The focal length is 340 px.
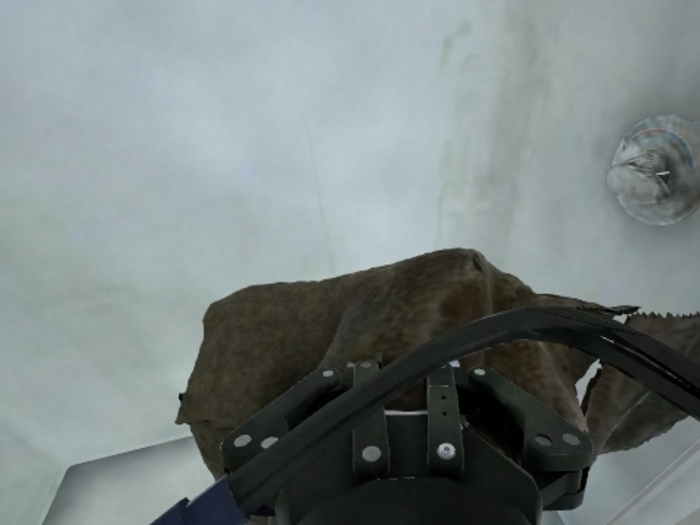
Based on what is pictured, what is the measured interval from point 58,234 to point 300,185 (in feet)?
1.687

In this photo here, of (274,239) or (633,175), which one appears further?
(274,239)

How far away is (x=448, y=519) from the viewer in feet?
0.236

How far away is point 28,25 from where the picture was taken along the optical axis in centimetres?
60.5

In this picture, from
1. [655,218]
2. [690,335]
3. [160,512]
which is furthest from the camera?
[160,512]

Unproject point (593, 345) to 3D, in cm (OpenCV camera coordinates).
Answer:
(5.8, 1.9, 7.4)

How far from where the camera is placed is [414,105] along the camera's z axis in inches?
28.97

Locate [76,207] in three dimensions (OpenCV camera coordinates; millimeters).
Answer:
(-549, -117, 795)

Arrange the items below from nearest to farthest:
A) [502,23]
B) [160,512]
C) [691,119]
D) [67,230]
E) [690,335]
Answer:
1. [690,335]
2. [691,119]
3. [502,23]
4. [67,230]
5. [160,512]

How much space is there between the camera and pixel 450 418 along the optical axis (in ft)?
0.417

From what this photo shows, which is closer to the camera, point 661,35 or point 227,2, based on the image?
point 661,35

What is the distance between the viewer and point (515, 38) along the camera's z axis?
672 millimetres

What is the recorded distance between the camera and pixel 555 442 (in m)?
0.115

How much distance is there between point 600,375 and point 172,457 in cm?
146.3

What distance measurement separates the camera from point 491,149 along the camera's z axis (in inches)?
32.27

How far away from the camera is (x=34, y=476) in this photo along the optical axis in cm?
122.7

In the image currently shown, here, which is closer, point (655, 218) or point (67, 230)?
point (655, 218)

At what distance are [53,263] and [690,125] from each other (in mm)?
1241

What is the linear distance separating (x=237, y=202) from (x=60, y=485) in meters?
1.192

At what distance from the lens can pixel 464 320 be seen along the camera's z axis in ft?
0.702

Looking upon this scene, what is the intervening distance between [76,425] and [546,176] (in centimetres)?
157.4

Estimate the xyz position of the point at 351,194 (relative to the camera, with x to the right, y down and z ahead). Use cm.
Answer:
(1.4, -17.1, 85.1)

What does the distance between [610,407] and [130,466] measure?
1.538 m
